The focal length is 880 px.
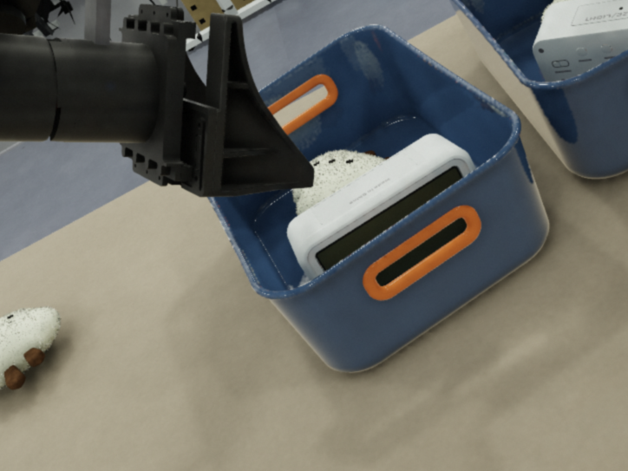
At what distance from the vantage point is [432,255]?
21.74 inches

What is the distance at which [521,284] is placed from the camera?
57.7 centimetres

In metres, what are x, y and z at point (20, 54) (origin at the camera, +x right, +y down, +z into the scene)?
(-0.150, -0.093, 0.459)

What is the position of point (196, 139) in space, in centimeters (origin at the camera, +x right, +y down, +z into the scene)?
(-6.5, -5.4, 49.5)

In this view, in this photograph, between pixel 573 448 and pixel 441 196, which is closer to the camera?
pixel 573 448

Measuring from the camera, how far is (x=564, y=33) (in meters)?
0.627

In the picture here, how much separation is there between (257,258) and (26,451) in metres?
0.252

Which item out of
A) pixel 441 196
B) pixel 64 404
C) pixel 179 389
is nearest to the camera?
pixel 441 196

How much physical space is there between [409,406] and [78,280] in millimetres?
441

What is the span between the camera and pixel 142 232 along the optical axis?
0.883m

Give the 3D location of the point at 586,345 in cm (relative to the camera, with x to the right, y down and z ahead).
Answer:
(16.1, 6.5, 51.6)

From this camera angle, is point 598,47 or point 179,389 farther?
point 179,389

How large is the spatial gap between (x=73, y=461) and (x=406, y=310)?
29.0 cm

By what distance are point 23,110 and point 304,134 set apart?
0.354m

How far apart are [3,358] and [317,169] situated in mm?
315

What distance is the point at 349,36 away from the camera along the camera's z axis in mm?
757

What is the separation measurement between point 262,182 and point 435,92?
0.215m

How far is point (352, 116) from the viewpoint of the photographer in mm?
790

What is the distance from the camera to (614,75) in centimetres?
55.2

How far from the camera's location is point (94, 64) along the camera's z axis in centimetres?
47.6

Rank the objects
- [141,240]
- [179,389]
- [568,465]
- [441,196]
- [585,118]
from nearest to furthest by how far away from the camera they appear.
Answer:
[568,465]
[441,196]
[585,118]
[179,389]
[141,240]

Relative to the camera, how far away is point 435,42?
0.877 meters

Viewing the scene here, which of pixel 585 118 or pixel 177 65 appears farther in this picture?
pixel 585 118
